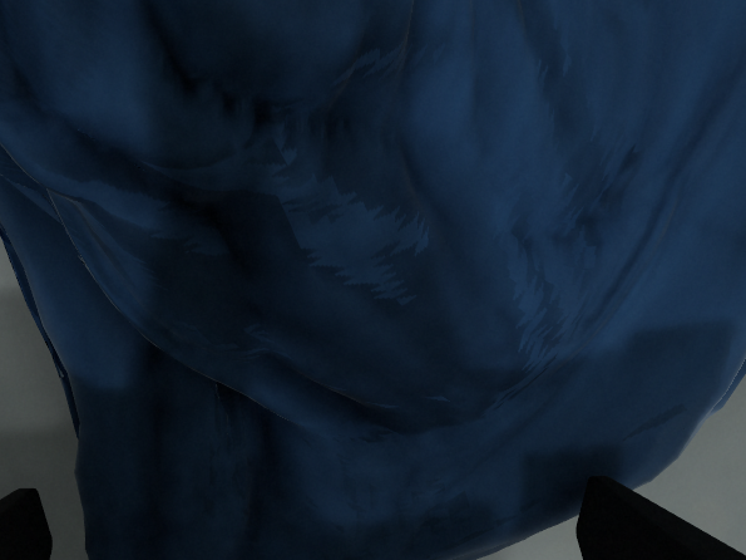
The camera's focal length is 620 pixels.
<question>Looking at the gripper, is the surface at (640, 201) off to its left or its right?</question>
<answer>right</answer>
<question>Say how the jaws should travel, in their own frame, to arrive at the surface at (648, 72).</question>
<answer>right by 5 cm; up by 7 cm; forward by 1 cm</answer>
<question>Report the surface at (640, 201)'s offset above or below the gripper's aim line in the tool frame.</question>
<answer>up by 5 cm</answer>
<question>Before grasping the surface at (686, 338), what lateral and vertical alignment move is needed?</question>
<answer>right by 6 cm; up by 3 cm</answer>
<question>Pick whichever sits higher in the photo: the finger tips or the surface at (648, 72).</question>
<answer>the surface at (648, 72)</answer>
